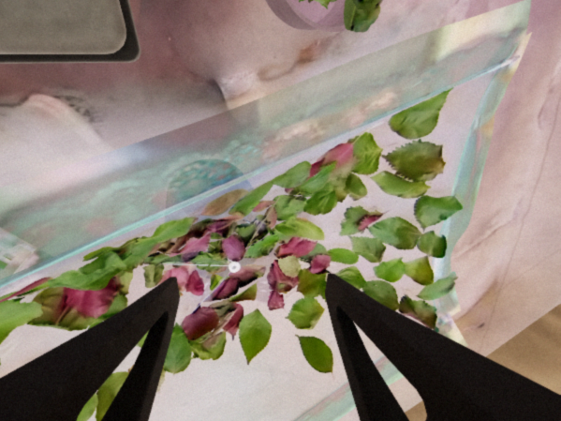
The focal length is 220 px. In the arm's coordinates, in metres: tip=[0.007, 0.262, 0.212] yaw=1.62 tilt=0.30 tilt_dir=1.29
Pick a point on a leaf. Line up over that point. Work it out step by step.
Leaf: pixel (425, 112)
Spot straight below the gripper: (217, 190)
Error right in the picture ~ 0.290 m
Error up in the picture ~ 0.058 m
Picture right, in the arm's axes = (cos(yaw), sin(yaw)) = (cos(1.62), sin(1.62)) = (-0.049, 0.999)
Picture up, in the arm's axes = (-sin(yaw), cos(yaw)) = (-0.999, -0.049)
Move = error right * picture right + error up * picture up = 0.290 * (-0.049, 0.999) + 0.058 * (-0.999, -0.049) = (-0.072, 0.287) m
Target = tip + move = (0.007, 0.262) + (-0.072, 0.287) = (-0.065, 0.549) m
Distance to move = sqrt((-0.072)**2 + 0.287**2) = 0.296 m
Lined up to begin with (within 0.02 m)? 0.296 >= 0.02, so no
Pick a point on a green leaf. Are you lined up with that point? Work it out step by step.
Green leaf: pixel (404, 190)
Spot straight below the gripper: (217, 190)
Error right in the picture ~ 0.285 m
Error up in the picture ~ -0.054 m
Picture right, in the arm's axes = (cos(yaw), sin(yaw)) = (cos(1.62), sin(1.62)) = (-0.049, 0.999)
Picture up, in the arm's axes = (-sin(yaw), cos(yaw)) = (-0.999, -0.049)
Move = error right * picture right + error up * picture up = 0.285 * (-0.049, 0.999) + (-0.054) * (-0.999, -0.049) = (0.040, 0.287) m
Target = tip + move = (0.007, 0.262) + (0.040, 0.287) = (0.047, 0.549) m
Distance to move = sqrt(0.040**2 + 0.287**2) = 0.290 m
Lined up (within 0.02 m)? 0.290 >= 0.02, so no
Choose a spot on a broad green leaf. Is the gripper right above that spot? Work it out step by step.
Broad green leaf: pixel (433, 205)
Spot straight below the gripper: (217, 190)
Error right in the picture ~ 0.348 m
Error up in the picture ~ -0.086 m
Picture right, in the arm's axes = (cos(yaw), sin(yaw)) = (cos(1.62), sin(1.62)) = (-0.049, 0.999)
Picture up, in the arm's axes = (-sin(yaw), cos(yaw)) = (-0.999, -0.049)
Move = error right * picture right + error up * picture up = 0.348 * (-0.049, 0.999) + (-0.086) * (-0.999, -0.049) = (0.069, 0.352) m
Target = tip + move = (0.007, 0.262) + (0.069, 0.352) = (0.076, 0.614) m
Distance to move = sqrt(0.069**2 + 0.352**2) = 0.359 m
Lined up (within 0.02 m)? 0.359 >= 0.02, so no
